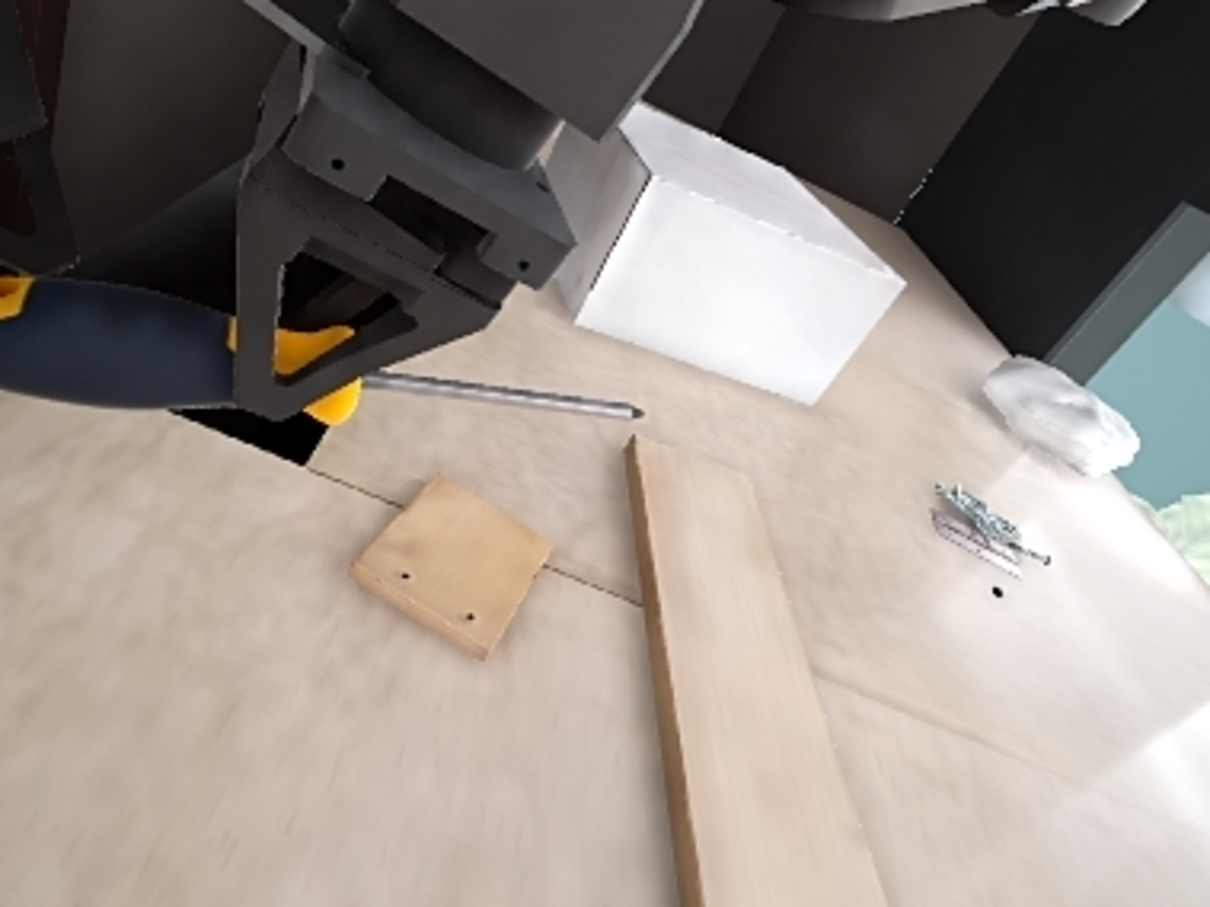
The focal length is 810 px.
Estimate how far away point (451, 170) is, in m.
0.169
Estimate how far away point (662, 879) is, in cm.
29.0
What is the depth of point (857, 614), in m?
0.474
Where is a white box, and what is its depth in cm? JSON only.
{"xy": [755, 253], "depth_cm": 60.0}
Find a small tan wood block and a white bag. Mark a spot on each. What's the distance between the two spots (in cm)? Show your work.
Small tan wood block: pixel (458, 534), depth ≈ 37.4 cm
White bag: pixel (1080, 429), depth ≈ 80.7 cm
Gap across the image ≈ 56.4 cm
Depth gap = 80.7 − 37.4 = 43.3 cm
Straight-line distance = √(gap across the image² + depth gap²) = √(56.4² + 43.3²) = 71.1 cm
